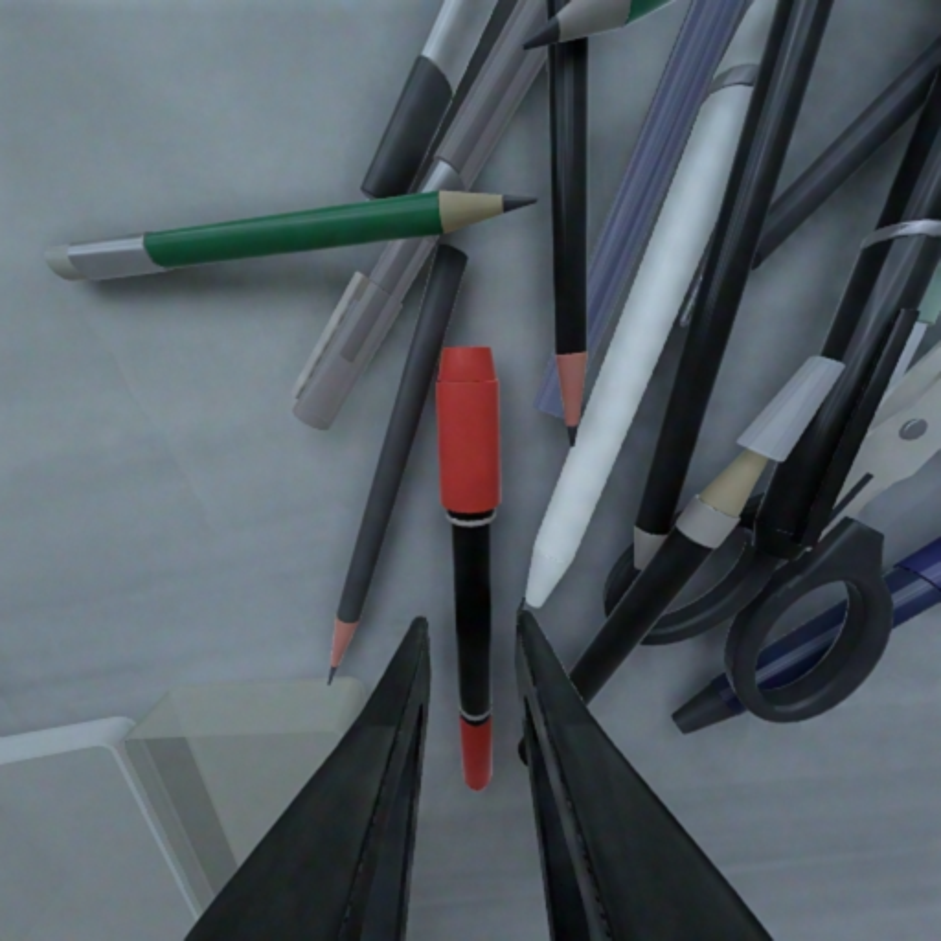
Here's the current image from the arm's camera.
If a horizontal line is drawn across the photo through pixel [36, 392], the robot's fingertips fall below it.
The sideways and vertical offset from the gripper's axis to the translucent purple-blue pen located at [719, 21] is 4.3 centimeters right and 12.7 centimeters up.
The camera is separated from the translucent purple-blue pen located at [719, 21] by 6.1 centimeters.
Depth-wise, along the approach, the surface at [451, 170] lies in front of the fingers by 2.4 centimeters.
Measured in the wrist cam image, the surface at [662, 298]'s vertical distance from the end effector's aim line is 8.3 centimeters up.
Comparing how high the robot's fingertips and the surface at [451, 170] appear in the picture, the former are lower.
